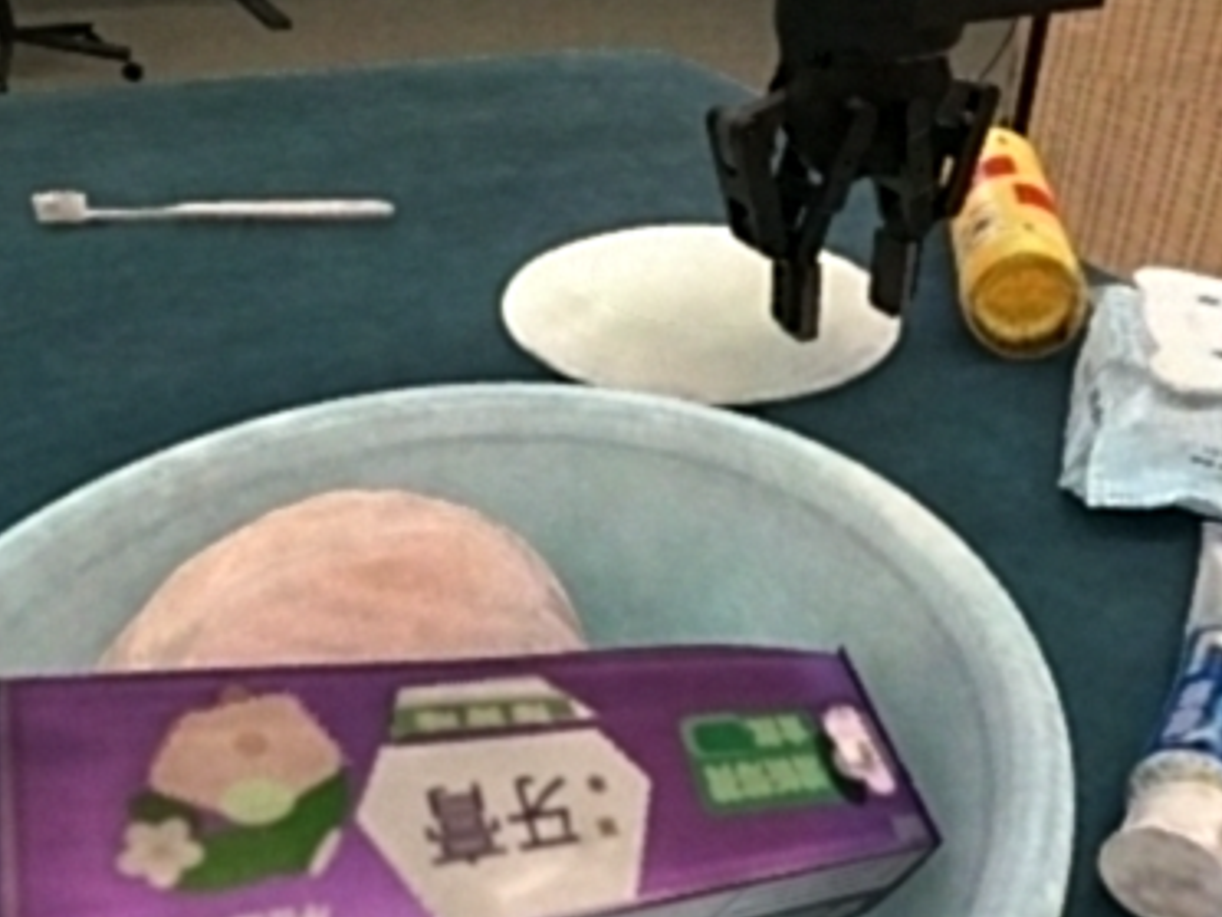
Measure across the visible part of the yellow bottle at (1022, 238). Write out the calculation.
True size ~ 5.7 cm
Edges: (956, 265), (1060, 224)
Size in the image = sqrt((1060 - 956)**2 + (265 - 224)**2) = 112 px
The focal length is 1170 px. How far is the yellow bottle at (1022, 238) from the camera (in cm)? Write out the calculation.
Distance = focal length * true size / size in the image = 1170 * 5.7 / 112 = 59.5 cm
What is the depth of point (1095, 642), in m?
0.411
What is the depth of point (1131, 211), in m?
1.487
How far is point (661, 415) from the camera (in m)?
0.354
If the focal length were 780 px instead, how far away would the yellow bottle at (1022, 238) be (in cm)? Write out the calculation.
Distance = focal length * true size / size in the image = 780 * 5.7 / 112 = 39.7 cm
